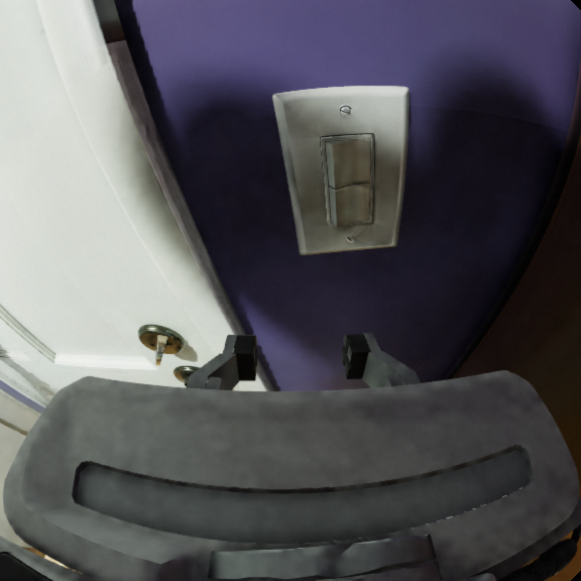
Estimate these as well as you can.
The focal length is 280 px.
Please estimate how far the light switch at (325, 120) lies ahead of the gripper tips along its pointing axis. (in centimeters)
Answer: 5.2 centimeters
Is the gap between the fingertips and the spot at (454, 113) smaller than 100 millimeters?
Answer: No
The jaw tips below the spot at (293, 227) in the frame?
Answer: Yes
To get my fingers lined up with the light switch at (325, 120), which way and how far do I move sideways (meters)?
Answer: 0.015 meters right
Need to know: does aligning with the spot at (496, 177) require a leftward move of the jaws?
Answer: No
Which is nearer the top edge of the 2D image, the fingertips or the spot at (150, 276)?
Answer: The spot at (150, 276)
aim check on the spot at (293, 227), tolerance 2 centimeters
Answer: No
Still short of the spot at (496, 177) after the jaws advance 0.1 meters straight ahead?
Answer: No
